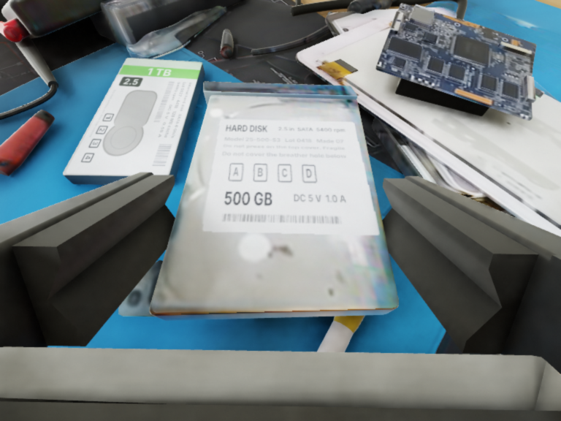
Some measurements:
**Question:** Find the depth of the spot at pixel (x=210, y=166).
**Answer:** About 109 mm

**Question:** Let me know the depth of the black cord at (x=33, y=104).
**Answer:** About 184 mm

**Question:** Can you see whether the spot at pixel (x=93, y=6) or the blue circuit board at (x=446, y=66) is farther from the camera?
**Answer:** The spot at pixel (x=93, y=6)

**Question:** What is the true 3D distance from the silver hard drive at (x=294, y=155) to the black cord at (x=33, y=104)?
**Answer:** About 190 mm

**Question:** I need to know: is the silver hard drive at (x=294, y=155) nearer the camera than the spot at pixel (x=201, y=50) is?
**Answer:** Yes

**Question:** Which sits in front relative to the camera, the small grey cylinder at (x=226, y=47) or the spot at pixel (x=319, y=250)?
**Answer:** The spot at pixel (x=319, y=250)

**Question:** Distance from camera: which is greater, the spot at pixel (x=342, y=294) or the spot at pixel (x=489, y=222)?
**Answer:** The spot at pixel (x=342, y=294)

**Question:** Distance of the small grey cylinder at (x=226, y=47) relative to the blue circuit board at (x=446, y=66)?
**Answer:** About 155 mm

